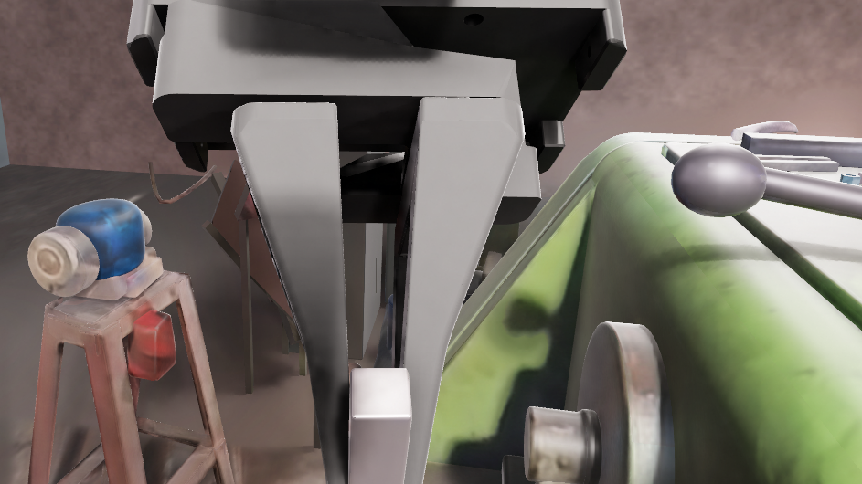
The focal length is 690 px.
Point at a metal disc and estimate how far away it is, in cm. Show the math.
Location: (579, 460)
Edges: (525, 477), (600, 477)
Size in the image = 600 - 525 = 75 px
Physical size ≈ 4.6 cm
Distance from the camera = focal length · physical size / size in the image = 690 · 4.6 / 75 = 42.3 cm
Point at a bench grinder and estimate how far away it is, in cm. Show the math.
Location: (78, 250)
Edges: (28, 260), (148, 244)
Size in the image = √((148 - 28)² + (260 - 244)²) = 121 px
Physical size ≈ 22.7 cm
Distance from the camera = focal length · physical size / size in the image = 690 · 22.7 / 121 = 129.4 cm
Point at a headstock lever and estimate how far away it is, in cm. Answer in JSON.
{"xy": [742, 183], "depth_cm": 30.2}
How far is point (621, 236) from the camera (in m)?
0.542
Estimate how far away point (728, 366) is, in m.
0.319
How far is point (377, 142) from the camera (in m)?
0.147
